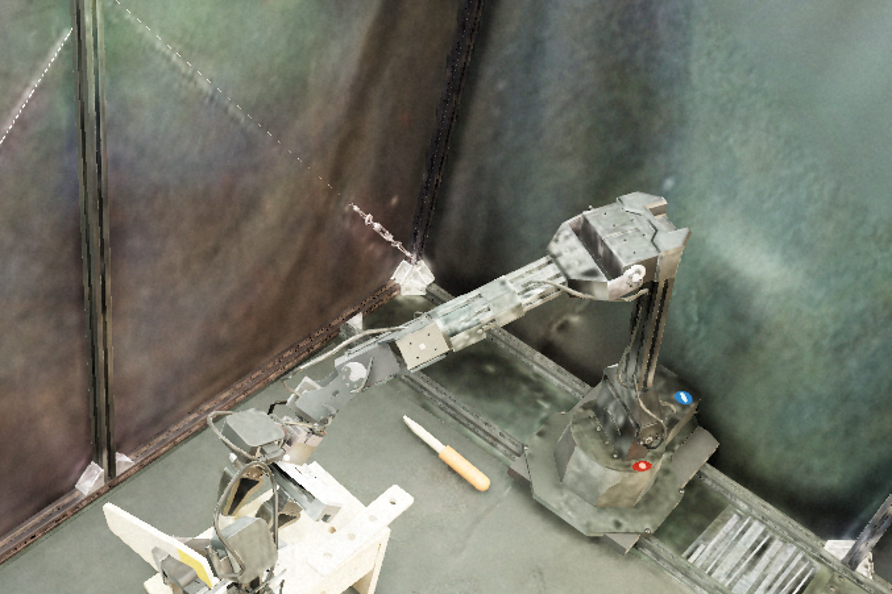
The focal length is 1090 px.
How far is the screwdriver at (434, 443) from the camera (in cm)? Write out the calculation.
Real size ≈ 15.4 cm
Endpoints: (403, 417), (487, 487)
Size in the image = √((487 - 403)² + (487 - 417)²) = 109 px
Distance = focal length · real size / size in the image = 1090 · 15.4 / 109 = 154.0 cm
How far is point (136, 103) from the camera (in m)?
1.031
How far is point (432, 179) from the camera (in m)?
1.563
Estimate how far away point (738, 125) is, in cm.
127.0
